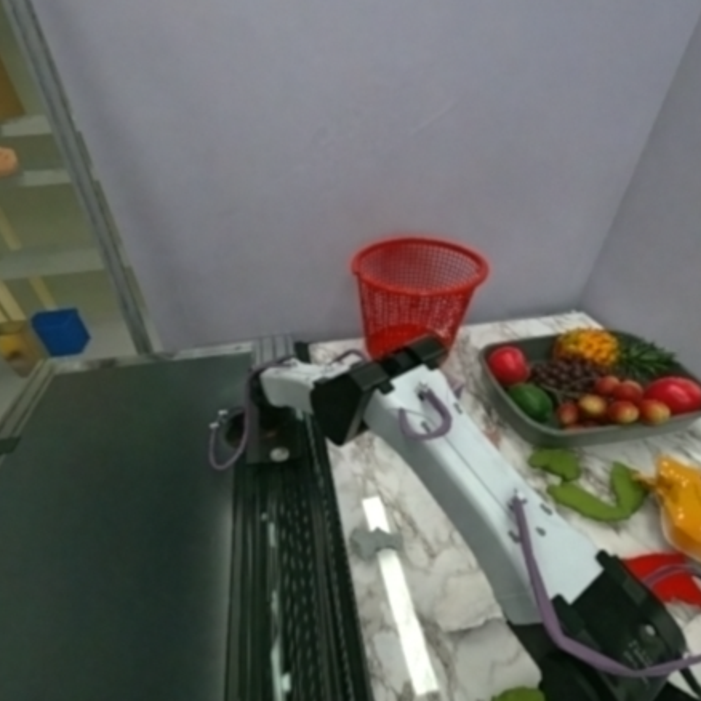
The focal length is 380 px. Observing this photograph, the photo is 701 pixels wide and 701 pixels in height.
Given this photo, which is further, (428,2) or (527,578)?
(428,2)

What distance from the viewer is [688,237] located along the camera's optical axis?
775mm

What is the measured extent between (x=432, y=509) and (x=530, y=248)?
2.196ft

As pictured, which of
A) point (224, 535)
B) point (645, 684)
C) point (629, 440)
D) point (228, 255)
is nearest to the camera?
point (645, 684)

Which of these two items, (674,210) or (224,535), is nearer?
(224,535)

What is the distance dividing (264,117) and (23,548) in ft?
2.56

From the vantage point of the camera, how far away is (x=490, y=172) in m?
0.82

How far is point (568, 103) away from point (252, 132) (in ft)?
1.94

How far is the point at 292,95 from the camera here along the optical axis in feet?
2.25

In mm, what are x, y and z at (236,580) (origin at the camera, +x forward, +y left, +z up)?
(469, 157, -309)

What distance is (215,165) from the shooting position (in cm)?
71.6

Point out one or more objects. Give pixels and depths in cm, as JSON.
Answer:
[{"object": "green curved strip", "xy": [620, 476], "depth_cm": 59.3}, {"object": "orange pineapple", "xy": [604, 356], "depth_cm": 73.8}, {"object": "red basket", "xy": [416, 293], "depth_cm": 64.3}]

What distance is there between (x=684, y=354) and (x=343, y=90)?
80.9 cm

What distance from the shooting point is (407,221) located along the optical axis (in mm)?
846

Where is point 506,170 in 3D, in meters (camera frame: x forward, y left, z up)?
(0.830, -0.305, 0.351)

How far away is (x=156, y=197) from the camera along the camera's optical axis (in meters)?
0.72

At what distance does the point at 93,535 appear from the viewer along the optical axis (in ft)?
1.69

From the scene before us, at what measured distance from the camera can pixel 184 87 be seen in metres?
0.65
